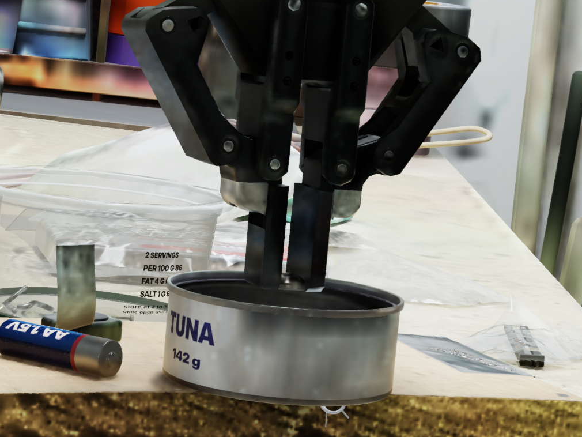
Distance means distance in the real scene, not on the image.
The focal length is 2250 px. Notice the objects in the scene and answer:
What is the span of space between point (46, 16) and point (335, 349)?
1.382 m

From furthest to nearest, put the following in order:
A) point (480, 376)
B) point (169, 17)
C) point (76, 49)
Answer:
point (76, 49), point (480, 376), point (169, 17)

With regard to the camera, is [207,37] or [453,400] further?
[207,37]

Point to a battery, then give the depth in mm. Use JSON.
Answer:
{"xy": [56, 349], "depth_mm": 804}

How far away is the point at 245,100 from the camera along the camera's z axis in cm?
80.5

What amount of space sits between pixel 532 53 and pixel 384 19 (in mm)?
1446

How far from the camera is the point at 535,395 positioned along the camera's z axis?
84.5 centimetres

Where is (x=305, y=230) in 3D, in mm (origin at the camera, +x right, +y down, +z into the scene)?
(5, 4, 811)

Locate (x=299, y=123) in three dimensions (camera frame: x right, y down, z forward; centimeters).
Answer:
(0.9, -9.1, 216.0)

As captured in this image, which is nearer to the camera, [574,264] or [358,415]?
[358,415]

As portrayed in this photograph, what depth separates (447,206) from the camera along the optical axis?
1.609 metres

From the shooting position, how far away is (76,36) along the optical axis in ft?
6.960

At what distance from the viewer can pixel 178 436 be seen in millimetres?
786

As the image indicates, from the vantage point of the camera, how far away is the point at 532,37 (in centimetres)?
223.6

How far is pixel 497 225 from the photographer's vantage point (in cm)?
153.2

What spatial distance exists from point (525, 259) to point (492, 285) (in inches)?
4.87

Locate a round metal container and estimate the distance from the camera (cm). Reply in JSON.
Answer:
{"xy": [247, 331], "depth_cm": 77.5}

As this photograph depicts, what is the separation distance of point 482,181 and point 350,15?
152.8 cm

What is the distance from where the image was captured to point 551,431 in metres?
0.840
